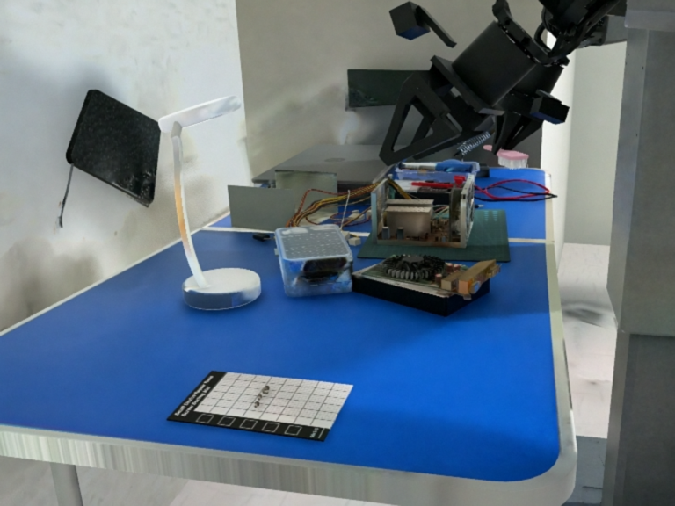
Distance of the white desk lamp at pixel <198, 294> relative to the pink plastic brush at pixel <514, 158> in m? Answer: about 0.483m
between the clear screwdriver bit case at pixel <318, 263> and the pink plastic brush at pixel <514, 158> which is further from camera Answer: the pink plastic brush
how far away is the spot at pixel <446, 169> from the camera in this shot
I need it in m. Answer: about 1.318m
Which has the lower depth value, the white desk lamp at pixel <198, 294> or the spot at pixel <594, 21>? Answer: the spot at pixel <594, 21>
